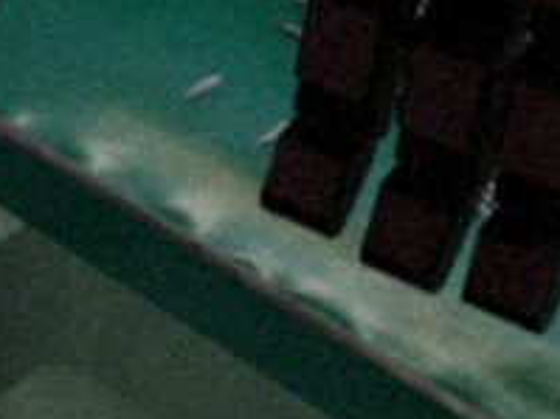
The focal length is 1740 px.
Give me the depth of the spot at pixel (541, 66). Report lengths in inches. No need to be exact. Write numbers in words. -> Twenty inches.
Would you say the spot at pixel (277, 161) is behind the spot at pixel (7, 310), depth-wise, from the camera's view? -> No.
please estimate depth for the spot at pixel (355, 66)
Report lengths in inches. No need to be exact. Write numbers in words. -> Twenty-one inches.
